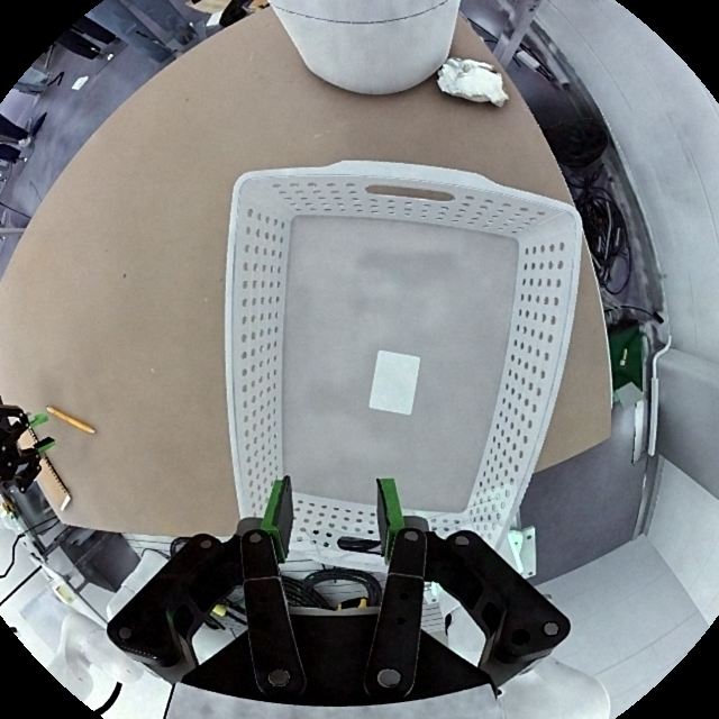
> Next: the surface at (247,132) or the crumpled paper at (478,78), which is closer to the camera?
the crumpled paper at (478,78)
> Which is nearer in depth, the white plastic basket at (366,320) or the surface at (560,91)?
the white plastic basket at (366,320)
> Depth ordering question: the surface at (589,513) in front of the surface at (598,266) relative to the camera?
no
> How much is the distance from the surface at (560,91) to the crumpled paper at (478,78)? Round it.
143 centimetres
> camera to the surface at (120,530) distance pls
Round it.
39 centimetres
